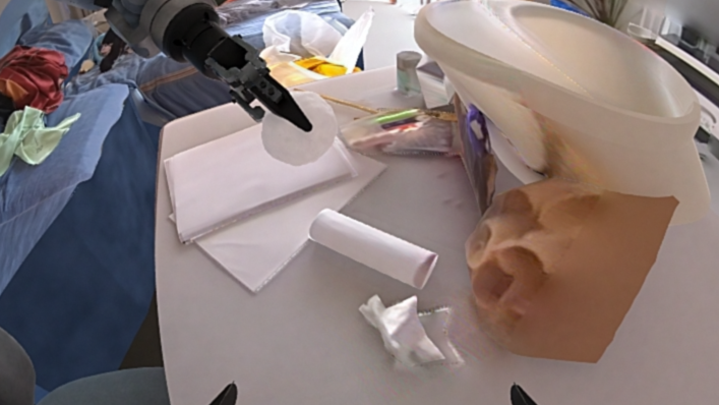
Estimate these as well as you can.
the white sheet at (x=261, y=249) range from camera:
0.380 m.
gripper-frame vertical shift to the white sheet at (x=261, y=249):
Down 0.071 m.
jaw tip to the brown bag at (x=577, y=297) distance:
0.240 m.
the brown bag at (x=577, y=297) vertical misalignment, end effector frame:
Down 0.069 m.
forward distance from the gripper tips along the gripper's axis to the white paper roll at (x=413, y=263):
0.197 m.
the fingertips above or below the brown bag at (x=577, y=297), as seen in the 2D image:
Below.
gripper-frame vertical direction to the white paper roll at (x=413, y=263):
Down.
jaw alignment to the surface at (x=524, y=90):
Right 0.123 m / up 0.104 m.
